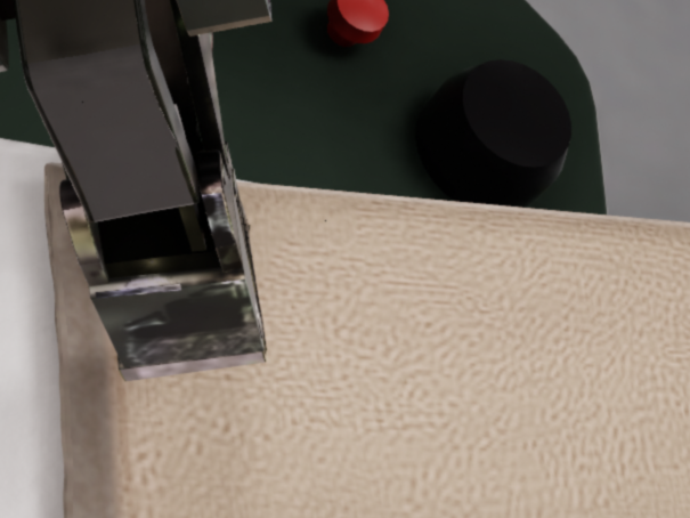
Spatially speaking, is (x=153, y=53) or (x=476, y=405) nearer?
(x=153, y=53)

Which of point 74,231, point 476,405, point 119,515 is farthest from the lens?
point 476,405

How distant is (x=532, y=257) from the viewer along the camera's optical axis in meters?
0.573

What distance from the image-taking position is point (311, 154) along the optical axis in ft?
3.801

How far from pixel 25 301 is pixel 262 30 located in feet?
2.191

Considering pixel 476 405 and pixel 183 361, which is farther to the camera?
pixel 476 405

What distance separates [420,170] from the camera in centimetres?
118.1

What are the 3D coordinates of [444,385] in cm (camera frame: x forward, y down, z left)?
(55.0, 2.7, -2.1)

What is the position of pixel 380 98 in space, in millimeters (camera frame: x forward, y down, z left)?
(1191, -74, -16)

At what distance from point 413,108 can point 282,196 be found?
64.9 cm

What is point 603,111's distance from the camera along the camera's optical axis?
1697mm

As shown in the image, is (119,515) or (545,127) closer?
(119,515)

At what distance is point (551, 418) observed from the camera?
0.559 m

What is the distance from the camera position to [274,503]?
1.704 feet

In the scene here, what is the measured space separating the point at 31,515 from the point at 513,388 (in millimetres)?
115

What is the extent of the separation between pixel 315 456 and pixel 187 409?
0.094ft

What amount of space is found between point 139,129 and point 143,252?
0.043m

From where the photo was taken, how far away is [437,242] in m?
0.563

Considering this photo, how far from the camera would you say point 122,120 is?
392mm

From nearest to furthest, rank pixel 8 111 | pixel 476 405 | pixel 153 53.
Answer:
pixel 153 53
pixel 476 405
pixel 8 111

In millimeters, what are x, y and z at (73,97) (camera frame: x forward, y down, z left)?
(383, -24, 40)

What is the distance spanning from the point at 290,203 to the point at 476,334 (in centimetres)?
4.9

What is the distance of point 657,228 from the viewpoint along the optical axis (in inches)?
23.37
